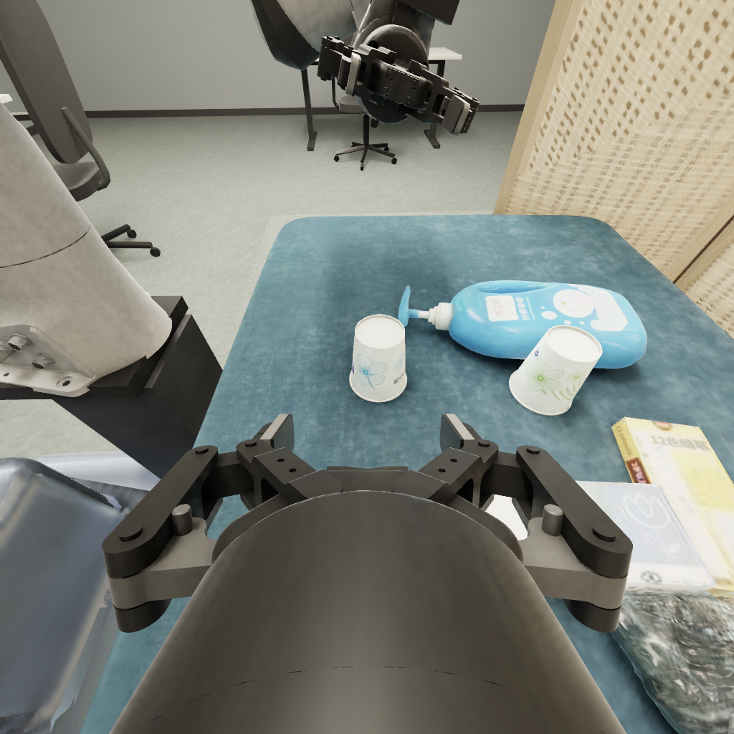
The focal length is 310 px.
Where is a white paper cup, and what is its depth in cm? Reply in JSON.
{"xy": [373, 374], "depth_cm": 33.7}
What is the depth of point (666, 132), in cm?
58.5
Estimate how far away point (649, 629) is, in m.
0.203
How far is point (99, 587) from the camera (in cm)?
36.7
